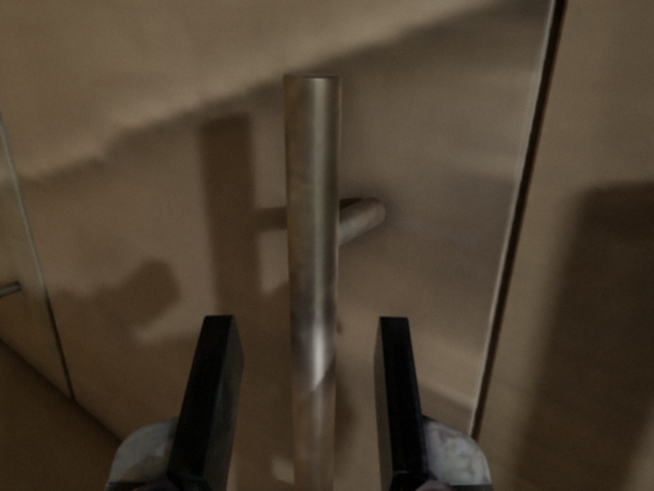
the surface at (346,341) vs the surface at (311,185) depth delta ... 59 millimeters
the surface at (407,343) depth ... 105 millimeters
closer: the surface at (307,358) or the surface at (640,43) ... the surface at (640,43)
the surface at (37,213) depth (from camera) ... 284 millimeters
